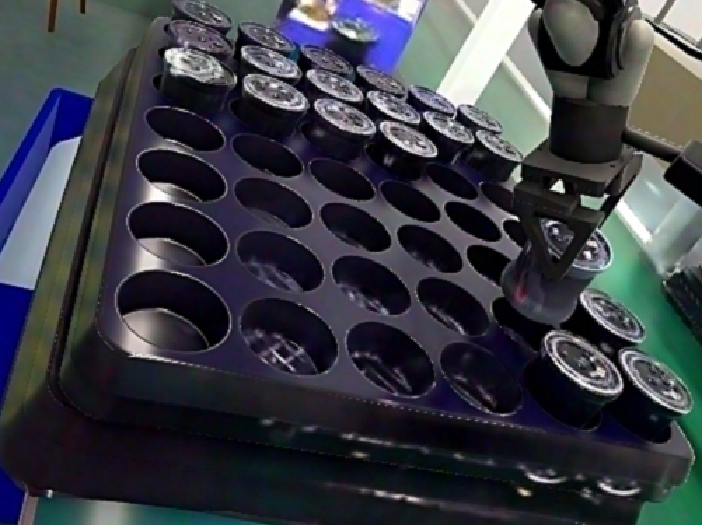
How far does the camera sit from the black cylinder at x=579, y=380? I need it in inches. Answer in JSON.
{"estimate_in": 21.2}
How far does the camera sit from the spot at x=236, y=454? I need it in inches. Answer in JSON.
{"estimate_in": 18.7}
How far does the camera sit from the spot at x=628, y=242? I need it in inches. Answer in JSON.
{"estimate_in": 49.3}
How far does the camera sit from the spot at x=577, y=268? I need it in inches. Answer in JSON.
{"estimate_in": 21.9}
How far does the camera sit from the spot at x=421, y=46? I need it in inches. Answer in JSON.
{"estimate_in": 68.1}
